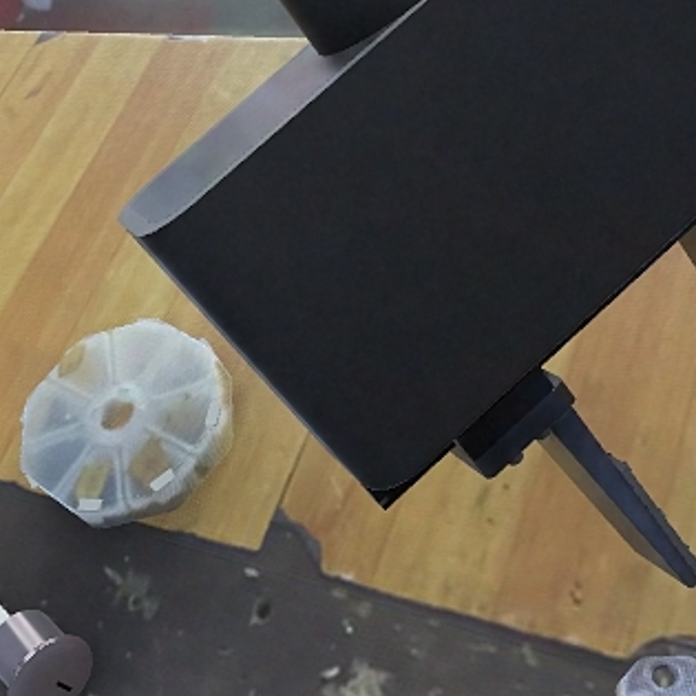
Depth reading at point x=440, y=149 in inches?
About 8.3 in

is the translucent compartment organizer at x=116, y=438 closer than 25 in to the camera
Yes

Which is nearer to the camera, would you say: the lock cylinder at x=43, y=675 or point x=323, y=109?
Point x=323, y=109

